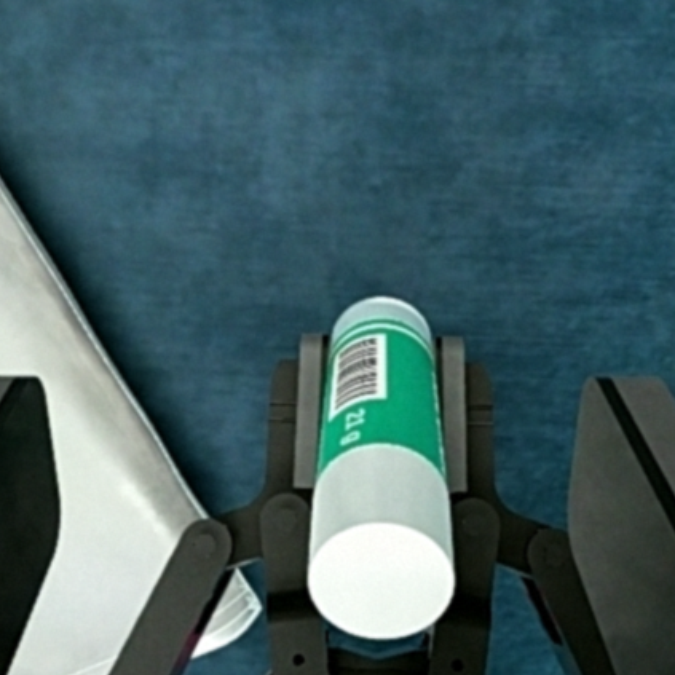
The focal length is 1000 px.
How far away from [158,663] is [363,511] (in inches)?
3.06

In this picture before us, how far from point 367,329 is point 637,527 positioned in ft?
0.495

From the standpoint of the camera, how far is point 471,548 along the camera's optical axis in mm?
226

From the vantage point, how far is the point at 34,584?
0.103 m

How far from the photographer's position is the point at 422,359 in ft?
0.755

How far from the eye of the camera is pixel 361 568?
0.173 metres

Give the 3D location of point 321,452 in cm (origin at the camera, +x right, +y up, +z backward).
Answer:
(-0.3, -2.3, -20.3)

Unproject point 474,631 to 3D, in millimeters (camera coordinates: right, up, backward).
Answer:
(29, -63, -217)

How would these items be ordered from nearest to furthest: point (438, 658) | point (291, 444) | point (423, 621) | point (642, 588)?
point (642, 588)
point (423, 621)
point (438, 658)
point (291, 444)

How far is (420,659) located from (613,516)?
13.9 cm

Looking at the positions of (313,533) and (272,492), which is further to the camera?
(272,492)

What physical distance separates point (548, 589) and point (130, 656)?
0.307 feet

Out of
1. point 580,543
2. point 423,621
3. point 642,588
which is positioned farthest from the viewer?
point 423,621

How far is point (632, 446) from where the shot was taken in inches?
3.53

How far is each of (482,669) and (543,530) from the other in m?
0.033

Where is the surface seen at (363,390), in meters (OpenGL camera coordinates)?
(0.005, -0.011, -0.211)

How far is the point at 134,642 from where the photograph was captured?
22.3cm

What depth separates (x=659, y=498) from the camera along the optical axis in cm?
8.3

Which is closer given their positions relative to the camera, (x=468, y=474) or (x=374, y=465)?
(x=374, y=465)

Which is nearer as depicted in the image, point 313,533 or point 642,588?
point 642,588

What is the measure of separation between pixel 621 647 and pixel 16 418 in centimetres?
6.1

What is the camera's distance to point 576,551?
4.28 inches

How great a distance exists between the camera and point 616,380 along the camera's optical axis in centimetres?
10.0
